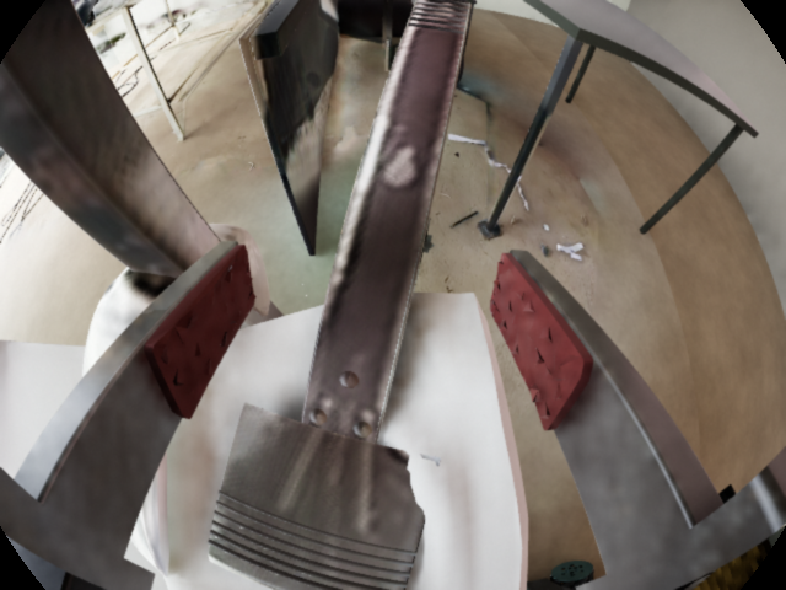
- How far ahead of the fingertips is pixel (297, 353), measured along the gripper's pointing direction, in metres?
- approx. 0.01 metres
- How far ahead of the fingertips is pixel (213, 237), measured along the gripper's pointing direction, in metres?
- approx. 0.03 metres
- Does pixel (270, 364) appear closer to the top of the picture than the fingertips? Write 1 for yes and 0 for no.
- 0
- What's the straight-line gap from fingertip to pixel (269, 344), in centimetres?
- approx. 5 centimetres
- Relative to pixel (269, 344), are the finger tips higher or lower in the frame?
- higher
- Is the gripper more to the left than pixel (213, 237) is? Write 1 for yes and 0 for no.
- 0
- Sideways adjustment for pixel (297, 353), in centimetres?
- 3 centimetres left
